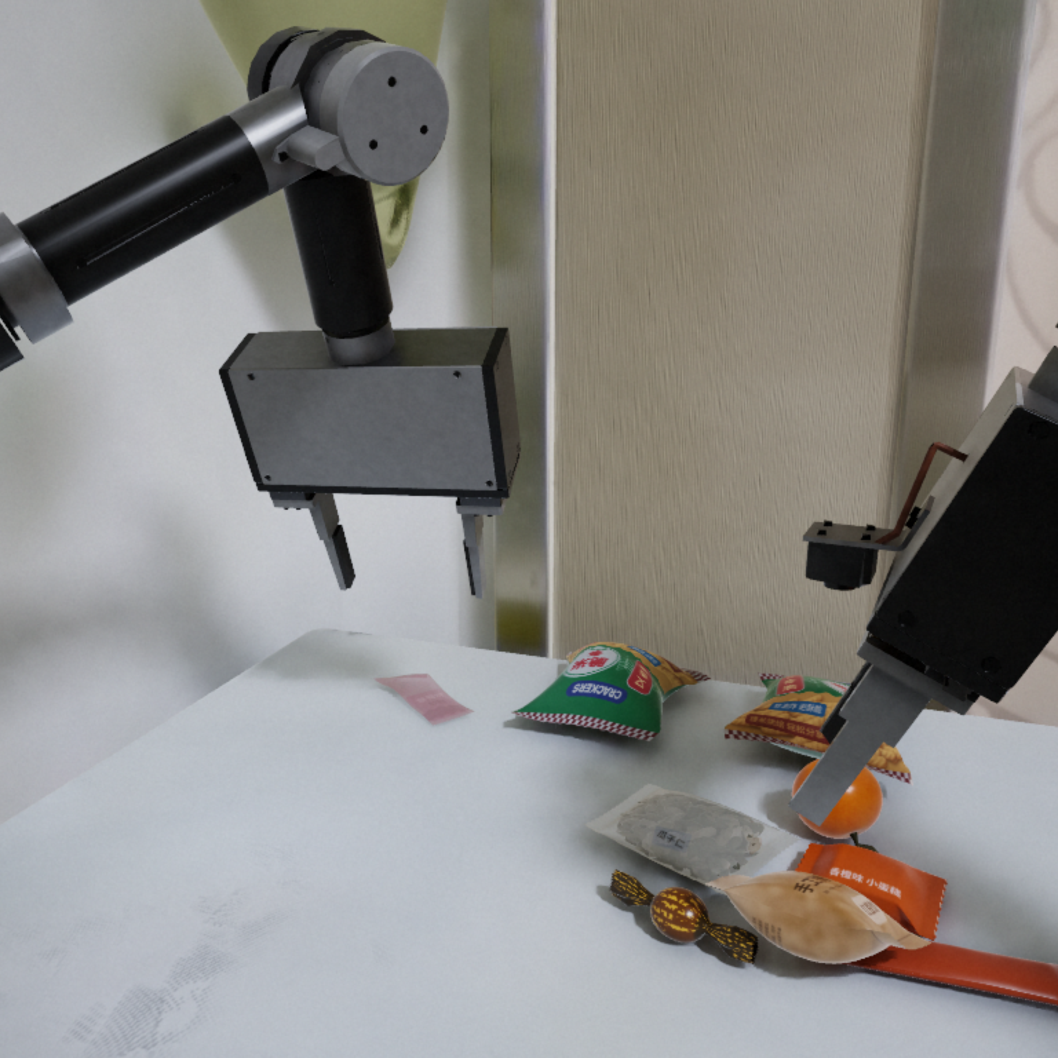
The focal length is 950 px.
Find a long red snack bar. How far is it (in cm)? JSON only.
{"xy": [1003, 970], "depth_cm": 40.9}
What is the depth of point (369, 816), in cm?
56.7
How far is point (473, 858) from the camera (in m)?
0.52
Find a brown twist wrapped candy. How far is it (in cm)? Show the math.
Pixel: (672, 919)
Opposite edges: (611, 893), (757, 938)
Apparent span = √((757 - 611)² + (938 - 893)²) = 153 px
Physical span ≈ 7.4 cm
Distance from the camera = focal length · physical span / apparent span = 950 · 7.4 / 153 = 45.9 cm
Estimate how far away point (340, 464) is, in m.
0.54
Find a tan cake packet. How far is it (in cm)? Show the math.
Pixel: (812, 922)
Opposite edges: (800, 957), (832, 879)
Apparent span = √((832 - 800)² + (957 - 879)²) = 84 px
Physical span ≈ 3.7 cm
Distance from the camera = focal length · physical span / apparent span = 950 · 3.7 / 84 = 41.8 cm
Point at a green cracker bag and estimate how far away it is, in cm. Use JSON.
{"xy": [617, 682], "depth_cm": 65.9}
